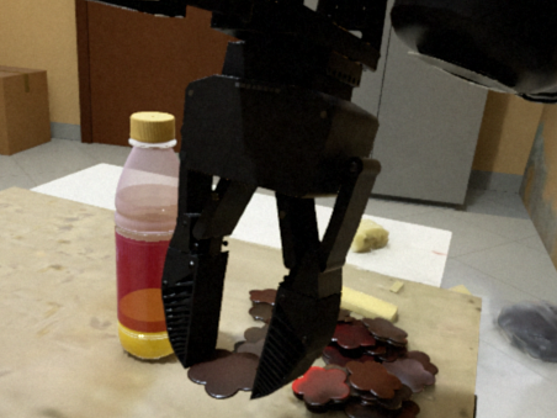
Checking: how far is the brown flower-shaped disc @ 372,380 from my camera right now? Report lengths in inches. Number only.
15.8

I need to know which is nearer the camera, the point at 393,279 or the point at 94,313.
point at 94,313

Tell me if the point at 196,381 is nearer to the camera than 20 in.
Yes

